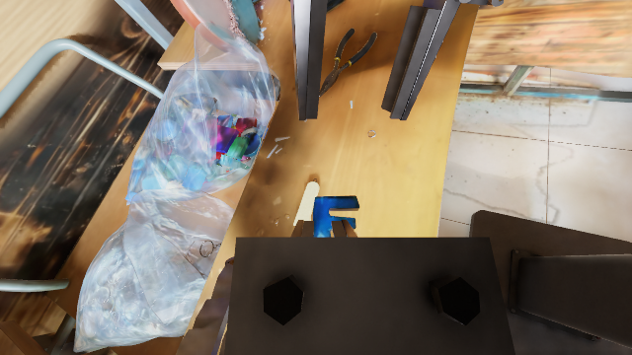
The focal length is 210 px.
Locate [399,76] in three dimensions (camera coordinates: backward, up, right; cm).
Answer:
(-14.2, 6.7, 5.5)

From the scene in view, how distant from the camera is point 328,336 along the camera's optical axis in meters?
0.020

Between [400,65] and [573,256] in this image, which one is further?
[573,256]

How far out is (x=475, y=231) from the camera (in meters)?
0.761

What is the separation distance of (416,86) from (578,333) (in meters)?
0.957

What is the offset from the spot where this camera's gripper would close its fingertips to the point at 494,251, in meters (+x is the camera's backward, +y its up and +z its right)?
(-0.566, -0.211, 0.601)

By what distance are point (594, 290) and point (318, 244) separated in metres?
0.730

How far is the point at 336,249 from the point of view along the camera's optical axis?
0.022 metres

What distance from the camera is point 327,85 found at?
300 mm

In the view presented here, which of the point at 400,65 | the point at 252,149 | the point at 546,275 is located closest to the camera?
the point at 400,65

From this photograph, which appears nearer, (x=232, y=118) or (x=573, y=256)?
(x=232, y=118)

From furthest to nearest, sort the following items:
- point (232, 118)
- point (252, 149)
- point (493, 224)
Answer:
point (493, 224), point (232, 118), point (252, 149)

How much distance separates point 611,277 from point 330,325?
0.702 meters

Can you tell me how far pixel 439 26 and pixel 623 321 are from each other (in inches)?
24.75

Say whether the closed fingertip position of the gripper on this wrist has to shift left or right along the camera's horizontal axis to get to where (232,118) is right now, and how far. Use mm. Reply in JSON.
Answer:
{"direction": "left", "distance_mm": 149}

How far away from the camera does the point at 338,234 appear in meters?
0.135

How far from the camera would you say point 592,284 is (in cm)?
43.8

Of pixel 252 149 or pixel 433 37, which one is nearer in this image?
pixel 433 37

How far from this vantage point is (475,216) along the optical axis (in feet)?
2.549

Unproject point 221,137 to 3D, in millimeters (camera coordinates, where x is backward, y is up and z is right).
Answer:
(-344, 64, -152)

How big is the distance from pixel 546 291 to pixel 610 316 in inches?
6.80

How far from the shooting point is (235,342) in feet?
0.066

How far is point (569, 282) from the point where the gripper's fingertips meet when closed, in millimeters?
697

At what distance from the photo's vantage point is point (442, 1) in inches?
4.26

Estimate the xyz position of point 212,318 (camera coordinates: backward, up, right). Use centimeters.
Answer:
(-6.0, -4.0, -2.9)

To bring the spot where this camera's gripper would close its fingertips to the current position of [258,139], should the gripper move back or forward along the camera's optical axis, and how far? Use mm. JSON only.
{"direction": "forward", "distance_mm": 179}
